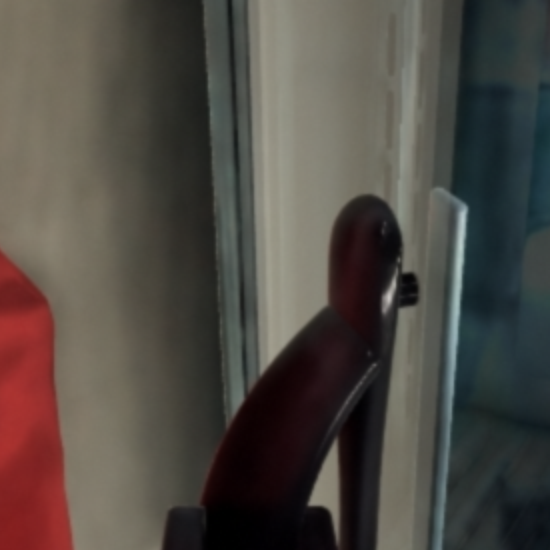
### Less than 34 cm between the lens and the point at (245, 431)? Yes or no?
Yes

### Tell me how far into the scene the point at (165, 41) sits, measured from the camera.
Maybe 31.2 cm.

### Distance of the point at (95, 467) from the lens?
The point at (95, 467) sits about 31.0 cm away.

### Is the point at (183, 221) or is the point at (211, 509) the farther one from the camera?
Farther: the point at (183, 221)

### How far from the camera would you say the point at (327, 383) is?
Roughly 14.6 cm from the viewpoint.

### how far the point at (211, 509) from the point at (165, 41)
19.4 cm

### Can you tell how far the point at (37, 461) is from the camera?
Its depth is about 24.8 cm.

